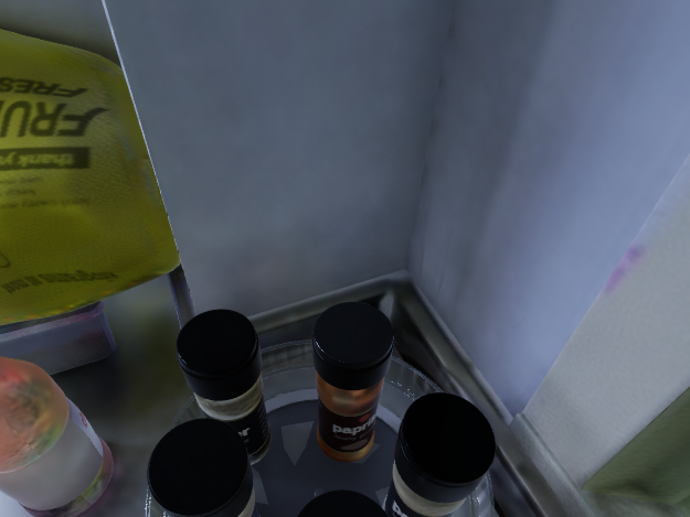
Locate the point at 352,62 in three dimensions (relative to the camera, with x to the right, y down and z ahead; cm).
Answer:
(0.3, -9.9, 26.3)

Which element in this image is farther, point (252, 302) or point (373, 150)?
point (252, 302)

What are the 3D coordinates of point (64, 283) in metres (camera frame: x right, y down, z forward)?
(-0.172, 0.016, 0.295)

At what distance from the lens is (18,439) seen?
226mm

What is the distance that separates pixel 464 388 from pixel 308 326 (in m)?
0.118

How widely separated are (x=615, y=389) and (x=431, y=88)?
0.184m

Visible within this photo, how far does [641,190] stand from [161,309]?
0.351 m

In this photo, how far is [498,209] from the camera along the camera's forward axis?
0.273m

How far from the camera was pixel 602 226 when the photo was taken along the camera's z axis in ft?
0.697

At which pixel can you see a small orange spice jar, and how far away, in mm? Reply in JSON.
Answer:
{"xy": [346, 327], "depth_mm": 245}

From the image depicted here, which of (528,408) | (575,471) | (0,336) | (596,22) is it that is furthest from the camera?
(0,336)

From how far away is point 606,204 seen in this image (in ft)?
0.682

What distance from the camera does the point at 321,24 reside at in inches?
9.58

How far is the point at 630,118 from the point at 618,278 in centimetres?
6.1

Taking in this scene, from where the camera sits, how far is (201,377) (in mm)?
230

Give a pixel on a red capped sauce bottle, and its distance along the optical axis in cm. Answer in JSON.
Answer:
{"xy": [3, 413], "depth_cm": 22.1}

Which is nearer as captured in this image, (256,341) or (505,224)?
(256,341)

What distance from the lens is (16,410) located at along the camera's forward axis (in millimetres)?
225

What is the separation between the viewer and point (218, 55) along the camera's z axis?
0.231 metres
